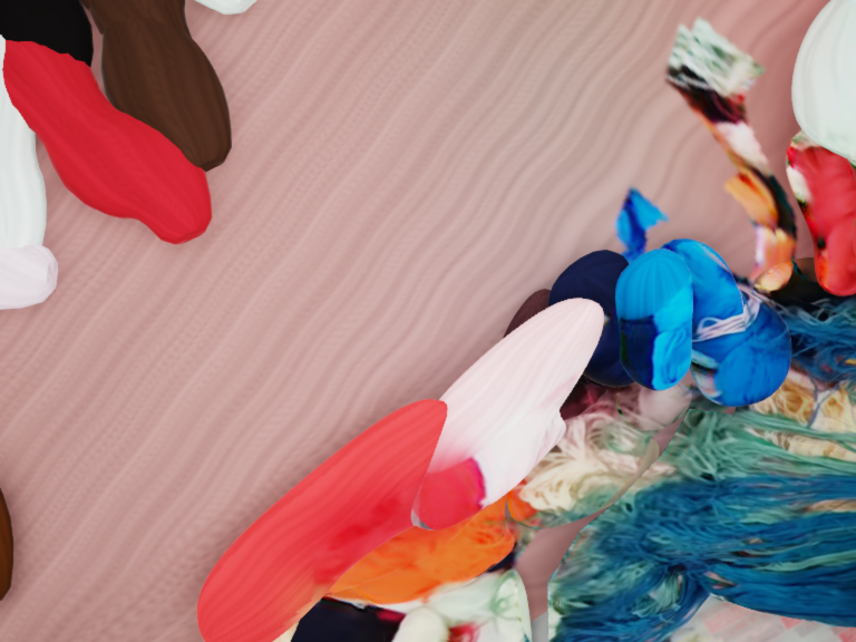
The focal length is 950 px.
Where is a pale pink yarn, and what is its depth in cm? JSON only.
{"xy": [548, 361], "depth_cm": 72.7}
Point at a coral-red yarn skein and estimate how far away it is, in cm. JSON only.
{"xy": [270, 573], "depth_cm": 74.8}
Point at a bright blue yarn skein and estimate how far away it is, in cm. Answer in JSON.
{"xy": [653, 304], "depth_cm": 74.2}
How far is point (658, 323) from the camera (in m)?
0.750
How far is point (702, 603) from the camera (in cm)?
92.6
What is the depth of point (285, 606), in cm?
76.4
